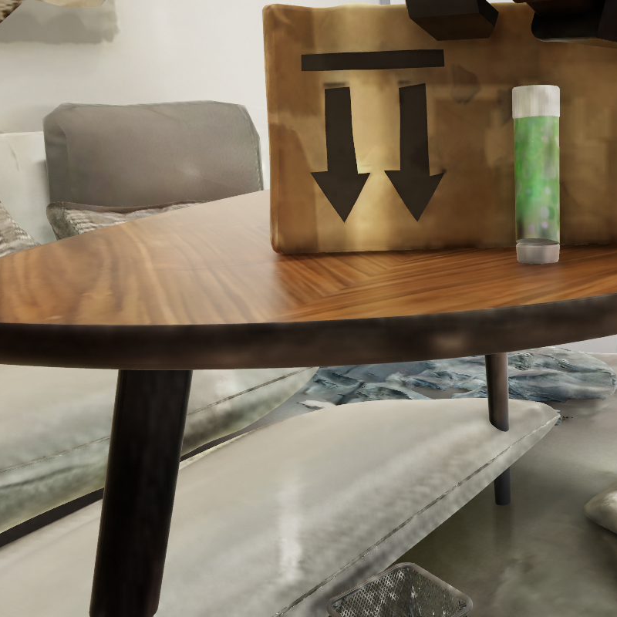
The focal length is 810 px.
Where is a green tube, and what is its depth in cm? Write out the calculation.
Position in the image: (541, 187)
Opposite edges: (536, 141), (538, 264)
Size in pixels = sqrt((538 - 536)^2 + (264 - 141)^2) = 123 px
Real size ≈ 5.0 cm
Depth = focal length * real size / size in pixels = 810 * 5.0 / 123 = 32.9 cm
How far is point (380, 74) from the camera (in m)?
0.35
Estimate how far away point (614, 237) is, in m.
0.37
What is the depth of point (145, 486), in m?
0.39
